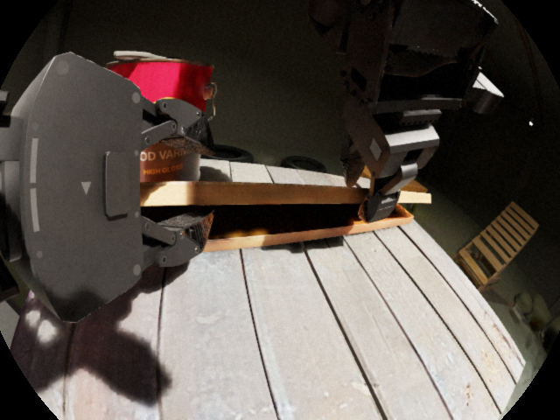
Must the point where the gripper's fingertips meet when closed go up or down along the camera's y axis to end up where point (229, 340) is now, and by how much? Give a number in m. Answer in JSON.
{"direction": "down", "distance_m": 0.132}

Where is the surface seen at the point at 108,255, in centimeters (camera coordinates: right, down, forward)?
(-5.8, 1.5, 5.3)

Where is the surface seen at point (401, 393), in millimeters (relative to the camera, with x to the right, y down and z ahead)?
(110, 166, 115)

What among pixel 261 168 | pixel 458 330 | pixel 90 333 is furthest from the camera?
pixel 261 168

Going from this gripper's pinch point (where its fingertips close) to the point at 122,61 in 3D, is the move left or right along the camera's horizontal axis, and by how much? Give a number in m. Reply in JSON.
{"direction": "left", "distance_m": 0.115}

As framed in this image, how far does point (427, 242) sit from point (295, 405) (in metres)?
0.380

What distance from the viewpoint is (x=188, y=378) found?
10.7cm

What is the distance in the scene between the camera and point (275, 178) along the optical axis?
1.396 ft

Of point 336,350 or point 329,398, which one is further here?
point 336,350

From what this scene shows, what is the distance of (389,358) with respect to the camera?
14.9 centimetres

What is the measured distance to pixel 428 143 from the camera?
129 mm

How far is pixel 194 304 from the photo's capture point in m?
0.162

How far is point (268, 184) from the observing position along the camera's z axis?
195 millimetres

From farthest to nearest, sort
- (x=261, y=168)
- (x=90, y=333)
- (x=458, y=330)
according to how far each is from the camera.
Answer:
(x=261, y=168) → (x=458, y=330) → (x=90, y=333)

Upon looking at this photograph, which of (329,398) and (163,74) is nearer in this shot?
(329,398)

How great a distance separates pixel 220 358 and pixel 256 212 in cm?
18.1

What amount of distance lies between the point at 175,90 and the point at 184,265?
0.668ft

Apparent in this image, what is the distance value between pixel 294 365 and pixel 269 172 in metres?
0.373

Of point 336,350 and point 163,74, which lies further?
point 163,74

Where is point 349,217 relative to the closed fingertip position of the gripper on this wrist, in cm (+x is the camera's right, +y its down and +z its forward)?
(17.5, 3.9, 11.7)

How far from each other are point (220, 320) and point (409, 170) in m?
0.201

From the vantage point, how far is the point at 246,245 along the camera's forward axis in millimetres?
232

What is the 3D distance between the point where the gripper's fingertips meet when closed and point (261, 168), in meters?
0.263

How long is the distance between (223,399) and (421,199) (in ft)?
1.303

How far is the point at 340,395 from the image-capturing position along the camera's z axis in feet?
0.378

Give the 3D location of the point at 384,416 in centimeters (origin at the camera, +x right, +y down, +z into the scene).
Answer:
(8.8, 17.3, 9.9)

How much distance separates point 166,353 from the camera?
11.7 centimetres
